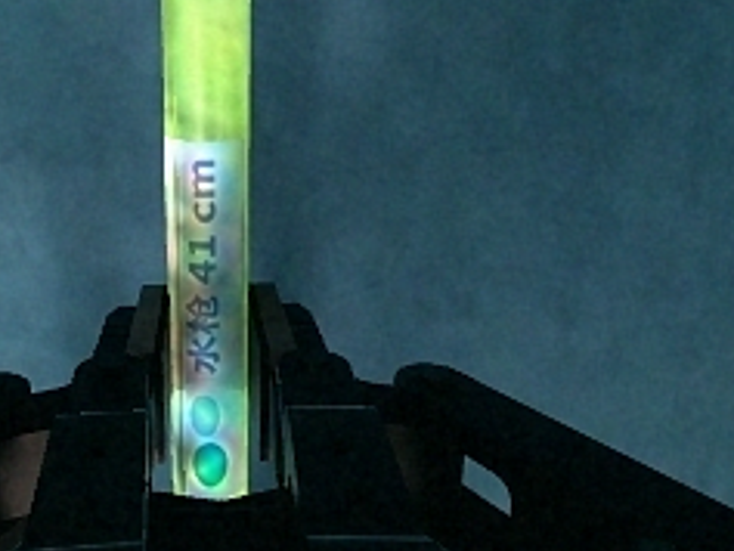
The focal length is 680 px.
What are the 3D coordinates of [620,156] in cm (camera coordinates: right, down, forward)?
(7.3, -3.9, 22.9)

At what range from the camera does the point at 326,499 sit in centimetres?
7.6

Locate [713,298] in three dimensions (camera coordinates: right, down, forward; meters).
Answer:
(0.107, 0.004, 0.254)

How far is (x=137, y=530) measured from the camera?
0.07m

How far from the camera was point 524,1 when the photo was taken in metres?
0.20

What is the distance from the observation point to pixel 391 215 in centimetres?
21.7

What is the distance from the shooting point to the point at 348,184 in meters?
0.21

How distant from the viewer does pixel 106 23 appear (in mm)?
176

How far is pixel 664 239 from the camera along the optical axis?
0.795ft

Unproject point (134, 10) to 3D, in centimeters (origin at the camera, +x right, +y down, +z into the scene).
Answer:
(-6.7, -7.6, 17.7)

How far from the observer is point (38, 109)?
17.9 cm

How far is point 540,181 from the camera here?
0.23 meters
